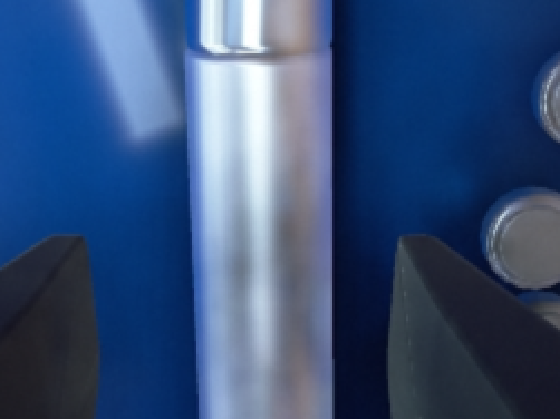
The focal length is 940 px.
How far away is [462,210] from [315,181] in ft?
0.06

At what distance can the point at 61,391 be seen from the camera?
6.6cm

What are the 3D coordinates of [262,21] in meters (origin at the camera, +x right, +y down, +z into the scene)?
(-0.001, -0.015, 0.072)

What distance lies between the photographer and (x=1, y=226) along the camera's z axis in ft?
0.30

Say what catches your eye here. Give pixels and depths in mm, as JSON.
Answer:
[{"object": "torch", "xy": [277, 188], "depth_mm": 77}]

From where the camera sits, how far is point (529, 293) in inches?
3.65

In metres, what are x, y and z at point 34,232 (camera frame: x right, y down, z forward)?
(-0.024, 0.002, 0.092)

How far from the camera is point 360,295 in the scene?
9.4 centimetres

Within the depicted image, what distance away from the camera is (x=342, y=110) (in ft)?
0.29

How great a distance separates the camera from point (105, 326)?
0.311 ft

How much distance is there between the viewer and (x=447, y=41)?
86 mm

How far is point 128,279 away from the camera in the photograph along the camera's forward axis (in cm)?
9.3

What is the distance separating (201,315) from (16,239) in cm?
2.1

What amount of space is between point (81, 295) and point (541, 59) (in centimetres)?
4.7
